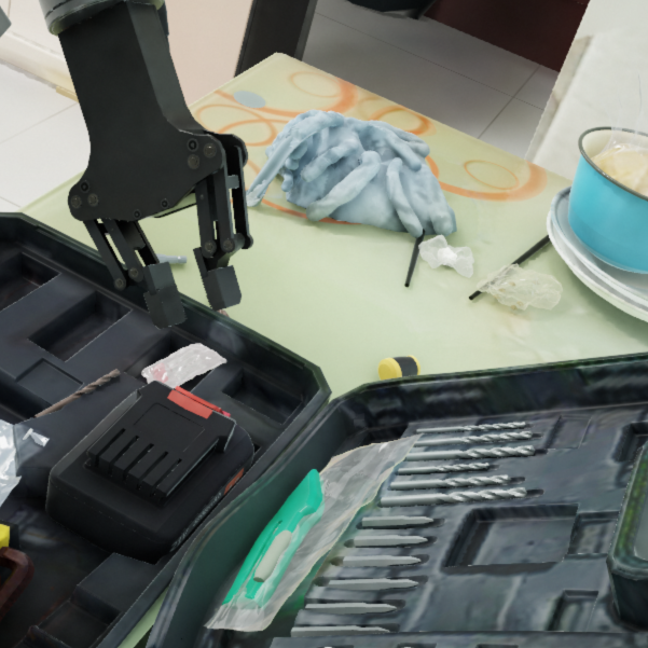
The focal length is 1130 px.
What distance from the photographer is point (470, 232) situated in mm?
982

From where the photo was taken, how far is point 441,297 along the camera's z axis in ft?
2.896

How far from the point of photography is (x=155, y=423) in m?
0.595

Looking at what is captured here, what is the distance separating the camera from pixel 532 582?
0.485 metres

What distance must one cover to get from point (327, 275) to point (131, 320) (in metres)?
0.203

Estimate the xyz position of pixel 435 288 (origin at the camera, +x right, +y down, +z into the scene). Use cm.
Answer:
(8.7, -2.8, 89.0)

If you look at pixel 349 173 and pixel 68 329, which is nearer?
pixel 68 329

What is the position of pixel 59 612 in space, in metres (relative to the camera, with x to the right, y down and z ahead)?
(-0.123, 0.135, 0.529)

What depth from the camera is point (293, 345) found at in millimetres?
779

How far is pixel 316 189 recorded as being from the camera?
929 mm

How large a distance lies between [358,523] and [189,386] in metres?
0.165

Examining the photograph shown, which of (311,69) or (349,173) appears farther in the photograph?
(311,69)

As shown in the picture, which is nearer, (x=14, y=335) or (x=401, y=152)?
(x=14, y=335)

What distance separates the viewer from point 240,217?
1.749ft

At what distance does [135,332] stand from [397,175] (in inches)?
12.75

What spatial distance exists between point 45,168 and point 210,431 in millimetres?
1847

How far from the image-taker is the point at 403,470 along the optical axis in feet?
2.018
